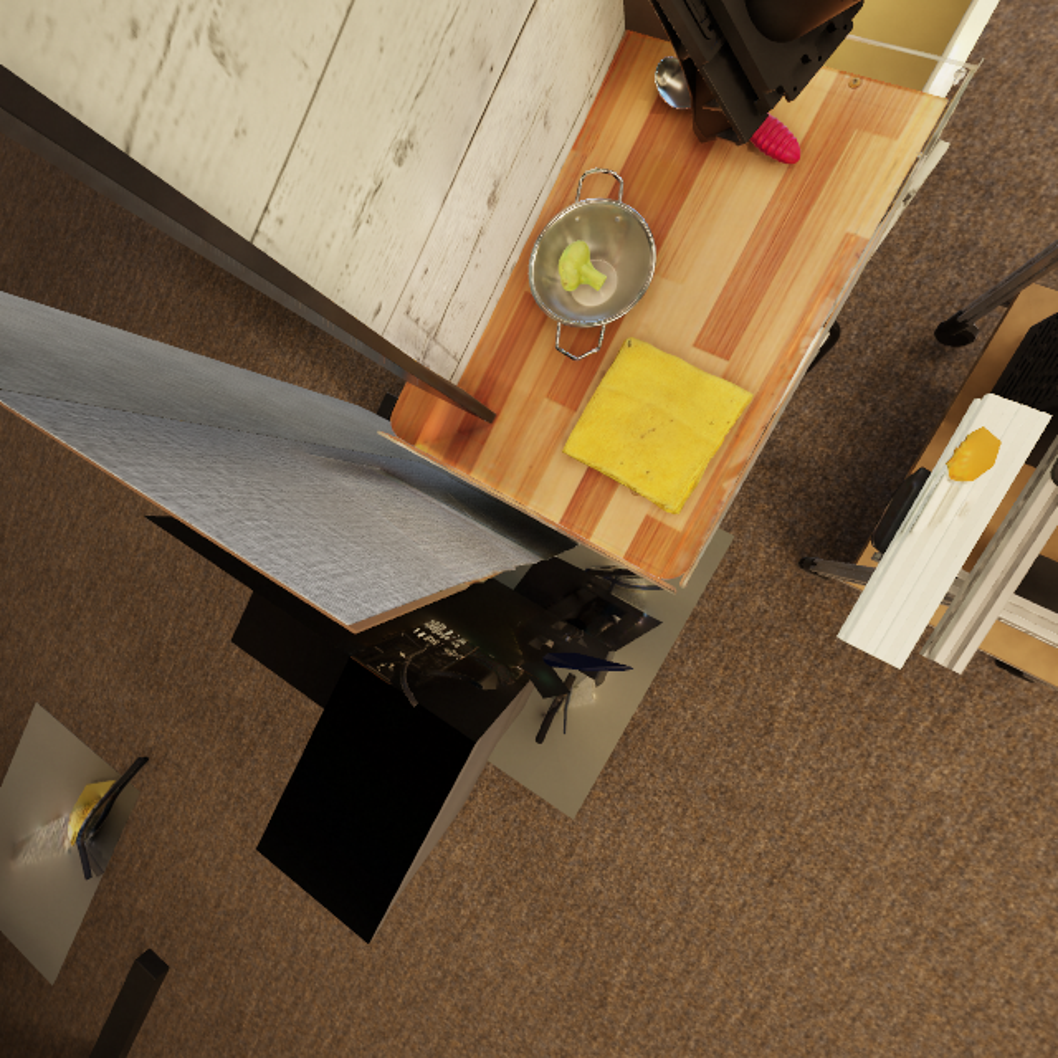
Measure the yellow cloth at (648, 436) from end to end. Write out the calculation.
Physical span ≈ 10.3 cm
Opposite edges: (622, 484), (690, 364)
Span in pixels = sqrt((690 - 622)^2 + (484 - 364)^2) = 138 px
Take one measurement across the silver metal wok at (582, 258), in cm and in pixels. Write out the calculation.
Physical span ≈ 9.6 cm
Opposite edges: (543, 229), (639, 300)
Span in pixels = sqrt((639 - 543)^2 + (300 - 229)^2) = 119 px
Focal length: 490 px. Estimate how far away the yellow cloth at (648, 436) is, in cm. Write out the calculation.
Distance from the camera = focal length * physical span / span in pixels = 490 * 10.3 / 138 = 36.6 cm
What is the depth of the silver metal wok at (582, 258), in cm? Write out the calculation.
Distance from the camera = focal length * physical span / span in pixels = 490 * 9.6 / 119 = 39.5 cm
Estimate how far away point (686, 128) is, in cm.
38.6
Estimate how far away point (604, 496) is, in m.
0.399
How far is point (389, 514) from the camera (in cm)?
34.2
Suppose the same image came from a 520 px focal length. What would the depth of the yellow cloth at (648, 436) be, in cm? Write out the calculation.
Distance from the camera = focal length * physical span / span in pixels = 520 * 10.3 / 138 = 38.8 cm
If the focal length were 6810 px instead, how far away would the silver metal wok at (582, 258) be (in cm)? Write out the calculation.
Distance from the camera = focal length * physical span / span in pixels = 6810 * 9.6 / 119 = 549.4 cm
